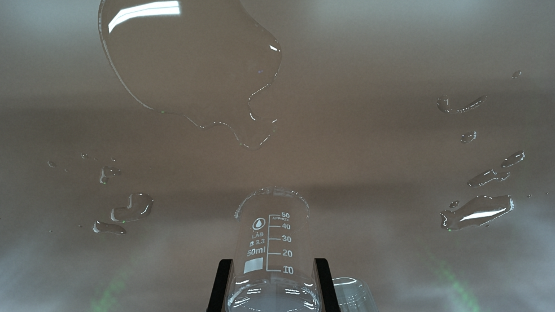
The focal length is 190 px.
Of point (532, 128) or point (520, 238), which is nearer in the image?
point (532, 128)

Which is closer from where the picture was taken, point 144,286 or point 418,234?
point 418,234

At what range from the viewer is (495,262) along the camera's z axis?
0.24m

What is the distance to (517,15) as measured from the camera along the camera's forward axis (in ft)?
0.34

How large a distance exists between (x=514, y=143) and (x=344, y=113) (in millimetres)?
134

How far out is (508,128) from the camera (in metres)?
0.14

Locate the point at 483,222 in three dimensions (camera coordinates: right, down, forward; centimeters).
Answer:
(20.0, 6.4, 19.4)

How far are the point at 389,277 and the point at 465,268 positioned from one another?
9.2 cm

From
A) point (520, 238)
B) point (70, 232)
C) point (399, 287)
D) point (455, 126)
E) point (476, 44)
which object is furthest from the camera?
point (399, 287)

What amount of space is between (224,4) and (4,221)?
265mm

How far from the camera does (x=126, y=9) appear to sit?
9.1cm

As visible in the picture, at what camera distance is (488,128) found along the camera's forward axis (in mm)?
139

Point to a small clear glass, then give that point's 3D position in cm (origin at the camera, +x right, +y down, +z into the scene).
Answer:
(254, 284), at (-0.9, 5.0, 7.7)

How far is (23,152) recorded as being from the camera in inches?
5.23

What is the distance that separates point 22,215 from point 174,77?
19.7 centimetres

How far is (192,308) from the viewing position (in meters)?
0.28

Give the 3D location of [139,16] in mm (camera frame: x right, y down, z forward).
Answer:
(-67, -69, 93)

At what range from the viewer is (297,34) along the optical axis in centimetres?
10.3
